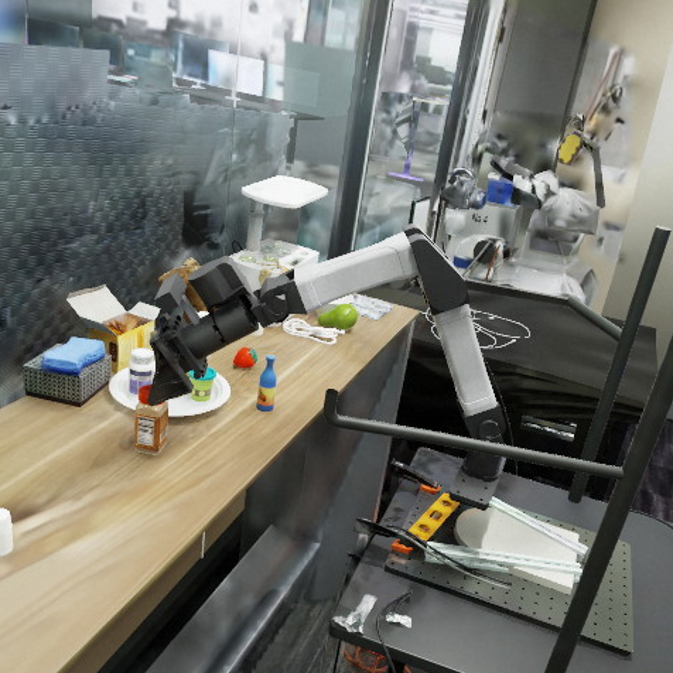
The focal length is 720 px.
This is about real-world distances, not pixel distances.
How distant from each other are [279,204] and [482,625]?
0.97 m

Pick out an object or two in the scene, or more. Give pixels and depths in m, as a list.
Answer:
- white indoor herb planter (262, 191): 1.676 m
- blue kitchen sponge (85, 355): 1.303 m
- red lidded spice jar (150, 426): 1.170 m

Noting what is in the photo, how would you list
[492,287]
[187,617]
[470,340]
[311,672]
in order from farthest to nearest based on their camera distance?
[187,617], [311,672], [492,287], [470,340]

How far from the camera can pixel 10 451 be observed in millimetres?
1147

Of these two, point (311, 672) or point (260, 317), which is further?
point (311, 672)

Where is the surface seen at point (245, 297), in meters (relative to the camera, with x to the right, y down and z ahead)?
(-0.137, -0.058, 1.114)

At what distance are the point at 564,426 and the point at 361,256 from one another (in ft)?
3.86

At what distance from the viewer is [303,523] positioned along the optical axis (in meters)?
2.26

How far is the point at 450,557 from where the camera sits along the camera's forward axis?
1.24m

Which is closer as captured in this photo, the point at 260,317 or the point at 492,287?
the point at 260,317

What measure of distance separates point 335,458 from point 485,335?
594mm

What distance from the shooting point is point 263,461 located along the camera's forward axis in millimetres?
1216

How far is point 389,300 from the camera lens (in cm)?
239.0

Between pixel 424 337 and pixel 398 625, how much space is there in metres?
1.12

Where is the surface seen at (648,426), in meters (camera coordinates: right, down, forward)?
(0.380, 0.109, 0.858)

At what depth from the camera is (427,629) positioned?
3.693ft

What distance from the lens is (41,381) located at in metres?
1.29

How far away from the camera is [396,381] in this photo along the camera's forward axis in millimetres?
2070
